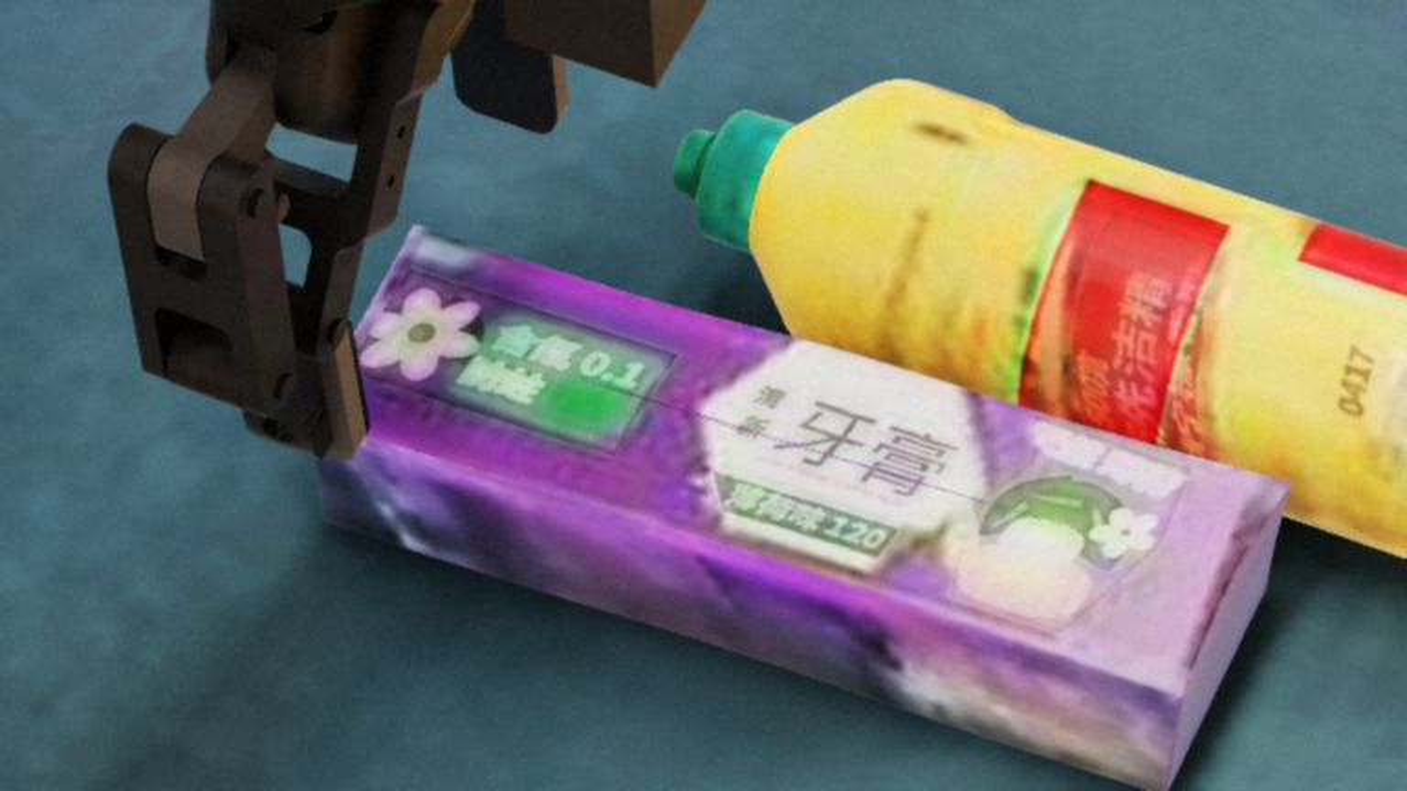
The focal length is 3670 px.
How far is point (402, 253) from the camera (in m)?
0.746
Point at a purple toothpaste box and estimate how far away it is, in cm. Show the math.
Location: (610, 449)
Edge pixels: (747, 655), (844, 351)
Apparent size = sqrt((844 - 747)**2 + (655 - 351)**2) = 319 px
Physical size ~ 6.3 cm
Depth = focal length * physical size / apparent size = 3670 * 6.3 / 319 = 72.5 cm
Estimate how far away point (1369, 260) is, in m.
0.714
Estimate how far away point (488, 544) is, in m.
0.736
